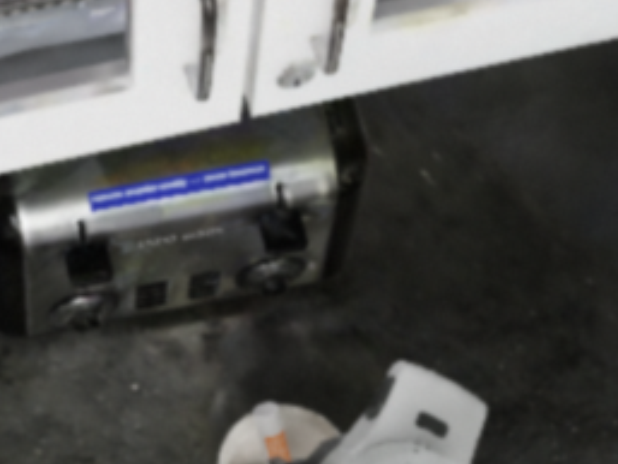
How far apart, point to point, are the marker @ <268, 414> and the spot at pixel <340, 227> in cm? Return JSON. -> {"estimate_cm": 16}
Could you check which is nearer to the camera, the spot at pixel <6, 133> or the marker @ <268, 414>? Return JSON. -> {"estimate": "spot at pixel <6, 133>"}
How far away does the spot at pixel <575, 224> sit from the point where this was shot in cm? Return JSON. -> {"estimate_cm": 196}
